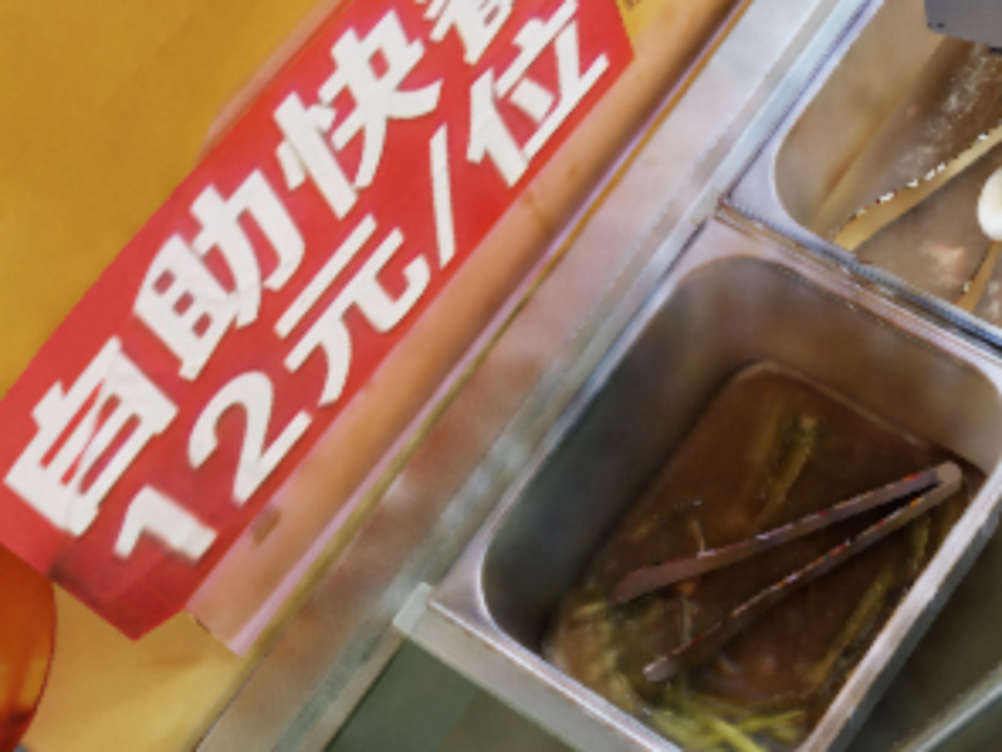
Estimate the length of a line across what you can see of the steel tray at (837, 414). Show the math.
Actual size ≈ 32.4 cm
Edge pixels: (602, 721), (889, 302)
Size in the image = √((889 - 602)² + (721 - 302)²) = 508 px
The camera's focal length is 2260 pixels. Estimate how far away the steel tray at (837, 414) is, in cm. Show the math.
Distance = focal length × actual size / size in the image = 2260 × 32.4 / 508 = 144.1 cm
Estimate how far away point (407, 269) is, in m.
1.443
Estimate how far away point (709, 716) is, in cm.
148.9
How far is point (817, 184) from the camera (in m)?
1.573
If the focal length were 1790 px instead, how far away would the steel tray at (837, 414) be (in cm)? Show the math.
Distance = focal length × actual size / size in the image = 1790 × 32.4 / 508 = 114.2 cm
